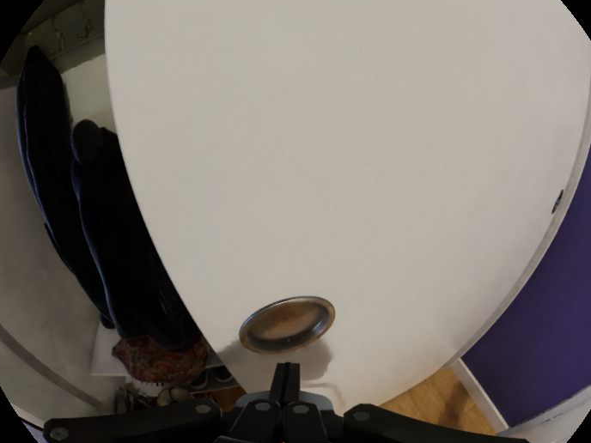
The point at (472, 355) — depth?

69.2 cm

Which is further into the scene, the point at (385, 276) or the point at (210, 149)?

the point at (385, 276)

Compute the depth of the point at (461, 94) in camera coordinates.

8.4 cm

how much behind the point at (451, 189) is the point at (117, 284)

26.0 cm

Can you tell how far the point at (130, 284) is from the camera?

38.5 cm

The point at (210, 149) to the point at (117, 284), how far?

48.1 cm

